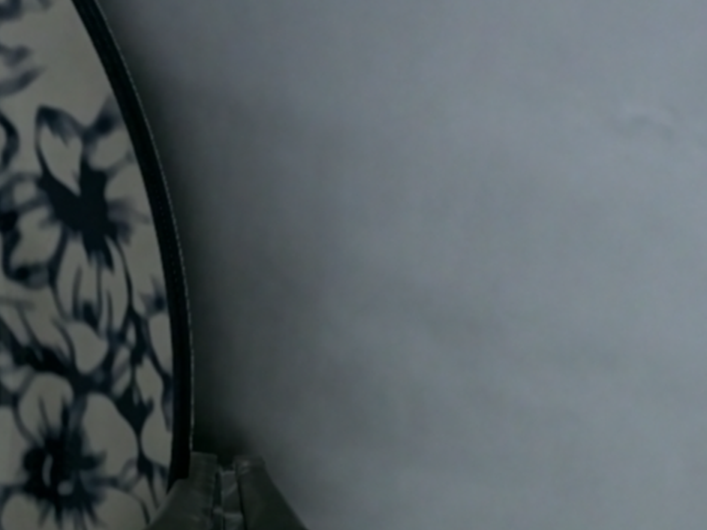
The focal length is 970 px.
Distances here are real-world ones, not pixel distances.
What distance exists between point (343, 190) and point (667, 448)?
6.6 centimetres

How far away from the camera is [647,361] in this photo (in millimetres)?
156

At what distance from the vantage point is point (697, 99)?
0.492 feet

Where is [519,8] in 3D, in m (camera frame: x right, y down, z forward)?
(0.023, -0.037, 0.145)

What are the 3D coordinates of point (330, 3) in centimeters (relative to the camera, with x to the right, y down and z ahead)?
(-0.4, -3.7, 14.1)

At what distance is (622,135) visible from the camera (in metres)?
0.150

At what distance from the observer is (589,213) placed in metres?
0.151

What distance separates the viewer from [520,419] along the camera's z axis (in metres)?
0.156

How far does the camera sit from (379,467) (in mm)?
154

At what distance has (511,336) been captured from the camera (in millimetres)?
153

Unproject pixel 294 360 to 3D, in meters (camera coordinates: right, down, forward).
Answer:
(-0.009, 0.015, 0.150)

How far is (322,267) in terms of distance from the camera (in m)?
0.148

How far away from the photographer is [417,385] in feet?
0.501
